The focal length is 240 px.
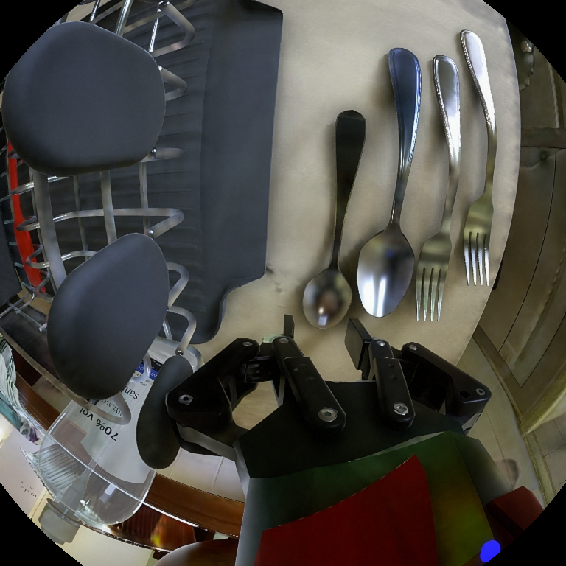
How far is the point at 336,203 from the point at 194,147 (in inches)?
3.74

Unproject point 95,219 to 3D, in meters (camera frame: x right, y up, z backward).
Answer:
(-0.156, 0.053, -0.151)

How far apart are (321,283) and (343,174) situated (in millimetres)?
72

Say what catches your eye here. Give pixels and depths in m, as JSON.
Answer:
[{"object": "silver fork", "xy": [448, 81], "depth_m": 0.088}, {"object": "dish drying rack", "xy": [94, 322], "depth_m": 0.044}, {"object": "silver spoon", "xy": [376, 292], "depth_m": 0.159}]

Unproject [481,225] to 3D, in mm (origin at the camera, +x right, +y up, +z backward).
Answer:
(144, 41, -127)

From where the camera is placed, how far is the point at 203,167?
0.128 m

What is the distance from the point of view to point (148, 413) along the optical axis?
69mm

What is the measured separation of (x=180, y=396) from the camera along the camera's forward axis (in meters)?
0.072

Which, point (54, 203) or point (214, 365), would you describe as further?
point (54, 203)

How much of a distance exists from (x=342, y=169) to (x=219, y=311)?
12.1 centimetres

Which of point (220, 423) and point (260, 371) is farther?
point (260, 371)

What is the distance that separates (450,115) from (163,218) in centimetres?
20.3

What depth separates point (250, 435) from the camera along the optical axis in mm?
63

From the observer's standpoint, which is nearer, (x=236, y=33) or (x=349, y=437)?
(x=349, y=437)

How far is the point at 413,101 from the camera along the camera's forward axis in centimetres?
9.6

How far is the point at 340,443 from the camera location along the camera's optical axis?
60mm

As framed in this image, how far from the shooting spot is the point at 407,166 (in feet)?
0.374

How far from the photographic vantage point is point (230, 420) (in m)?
0.072
